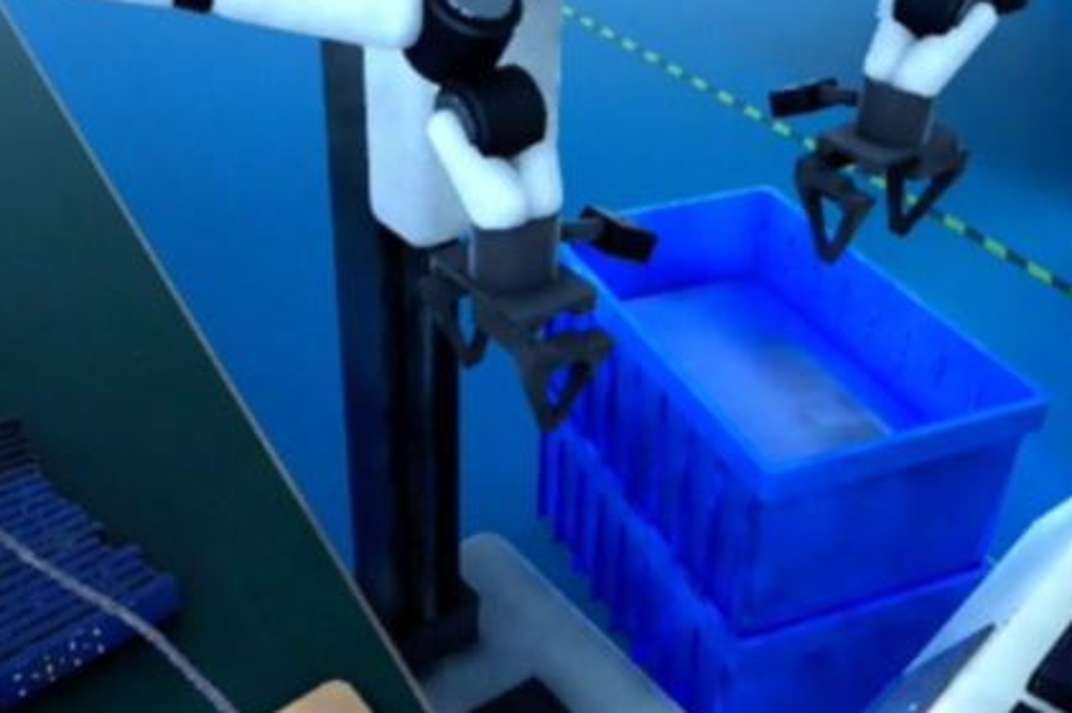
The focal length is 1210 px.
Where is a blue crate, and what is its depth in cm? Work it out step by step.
Position in the image: (637, 411)
Edge pixels: (659, 203), (933, 577)
Size in pixels = √((933 − 659)² + (577 − 203)²) = 464 px
Physical size ≈ 69.0 cm
Distance = focal length × physical size / size in pixels = 1210 × 69.0 / 464 = 179.9 cm
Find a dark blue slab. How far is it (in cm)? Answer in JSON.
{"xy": [34, 678], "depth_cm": 90.5}
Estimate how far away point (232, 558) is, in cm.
103.5
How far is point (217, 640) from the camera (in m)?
0.958
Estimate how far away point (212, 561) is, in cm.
103.3
